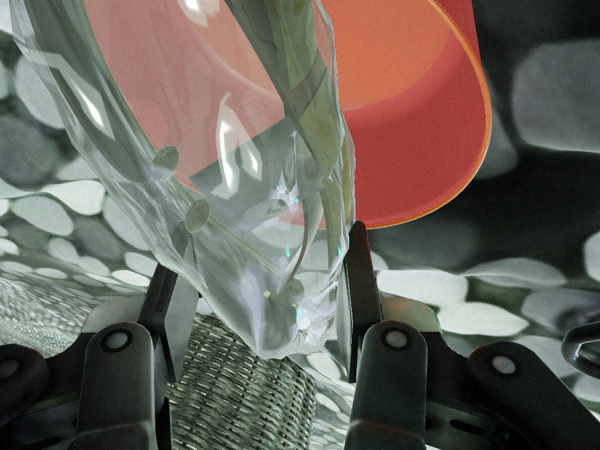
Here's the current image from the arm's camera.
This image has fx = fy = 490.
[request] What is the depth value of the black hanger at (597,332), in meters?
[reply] 0.202 m
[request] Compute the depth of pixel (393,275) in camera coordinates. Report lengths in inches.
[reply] 9.7 in
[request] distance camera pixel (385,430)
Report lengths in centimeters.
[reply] 7.5 cm
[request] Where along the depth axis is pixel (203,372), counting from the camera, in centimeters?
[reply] 39.8 cm
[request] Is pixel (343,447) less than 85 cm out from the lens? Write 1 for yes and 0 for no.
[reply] 1
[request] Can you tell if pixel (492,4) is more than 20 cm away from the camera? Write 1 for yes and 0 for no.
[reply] 0
